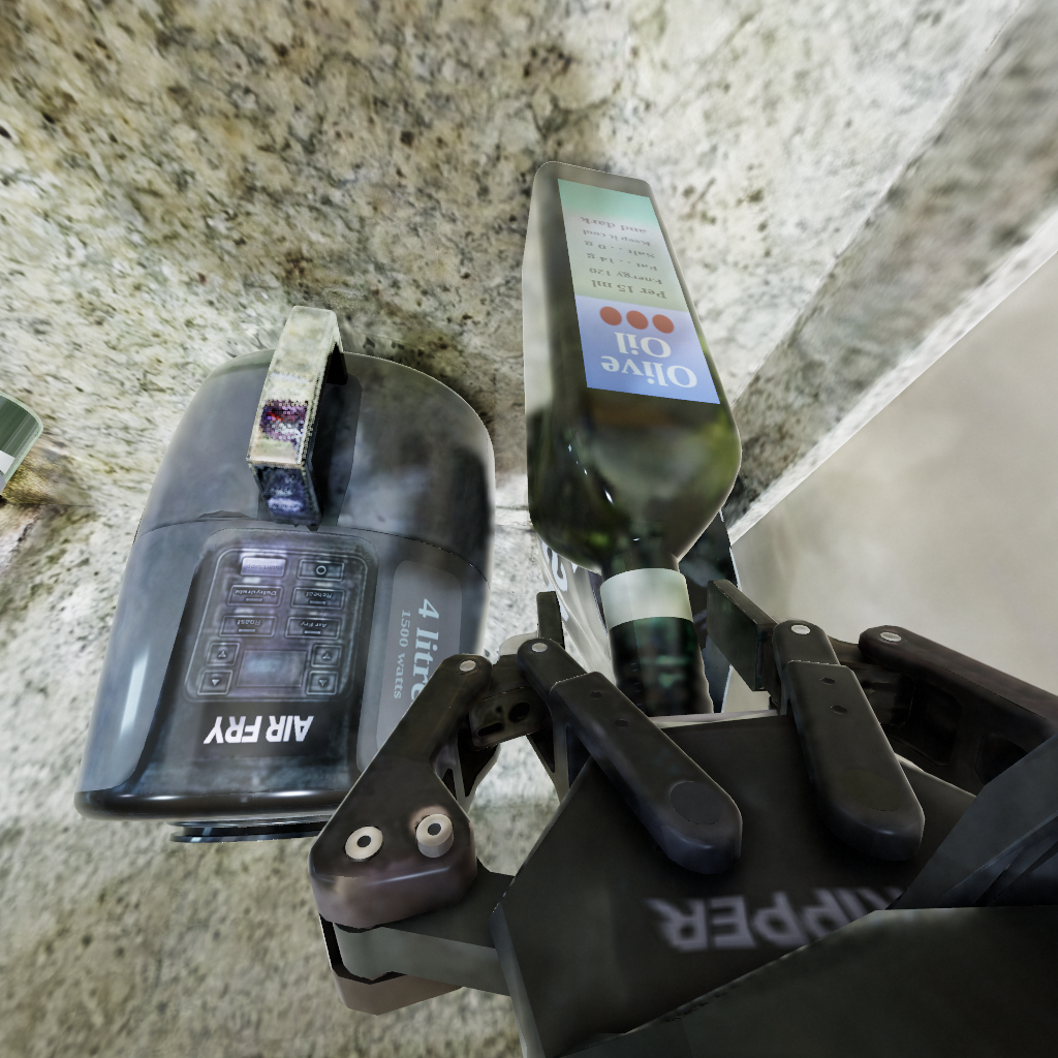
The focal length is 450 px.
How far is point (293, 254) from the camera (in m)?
0.30
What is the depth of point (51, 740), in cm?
42.8
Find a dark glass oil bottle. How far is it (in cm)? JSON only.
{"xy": [599, 449], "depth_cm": 15.5}
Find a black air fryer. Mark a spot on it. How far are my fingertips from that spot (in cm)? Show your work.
Where the fingertips would meet: pixel (630, 607), depth ≈ 16.6 cm
Black air fryer: pixel (329, 574), depth ≈ 27.1 cm
Ahead = object depth - fingertip depth = 27.1 - 16.6 = 10.5 cm
Right of the fingertips ≈ -15.8 cm
Down from the fingertips ≈ -0.1 cm
Total distance = √(ahead² + right² + down²) = √(10.5² + (-15.8)² + (-0.1)²) = 19.0 cm
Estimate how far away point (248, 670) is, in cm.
24.3
